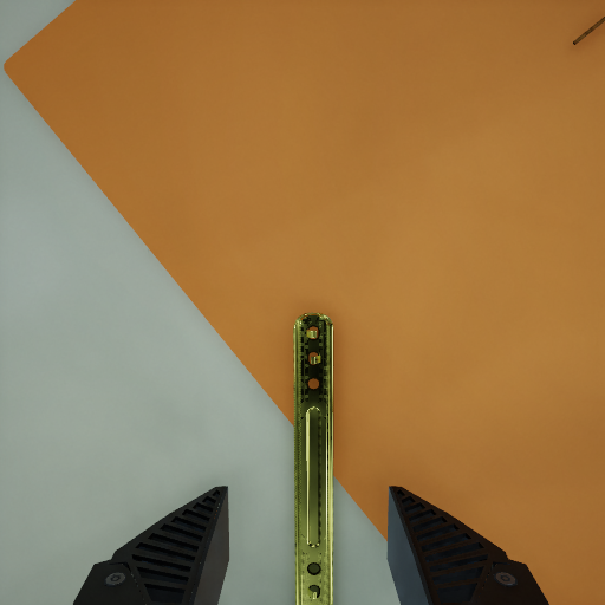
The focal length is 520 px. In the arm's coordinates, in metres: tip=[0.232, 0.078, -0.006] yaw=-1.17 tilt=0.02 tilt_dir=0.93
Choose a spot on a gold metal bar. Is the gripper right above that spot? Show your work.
Gold metal bar: pixel (318, 434)
Spot straight below the gripper: (308, 476)
Error right in the picture: about 0.005 m
Error up in the picture: about 0.019 m
Picture right, in the arm's axes = (cos(yaw), sin(yaw)) = (cos(-1.17), sin(-1.17)) = (0.390, -0.921)
Picture up, in the arm's axes = (-sin(yaw), cos(yaw)) = (0.921, 0.390)
Move = error right * picture right + error up * picture up = 0.005 * (0.390, -0.921) + 0.019 * (0.921, 0.390) = (0.019, 0.003) m
Goal = tip + move = (0.232, 0.078) + (0.019, 0.003) = (0.251, 0.081) m
Distance to move = sqrt(0.019^2 + 0.003^2) = 0.019 m
Lined up (within 0.02 m)? 0.019 < 0.02, so yes
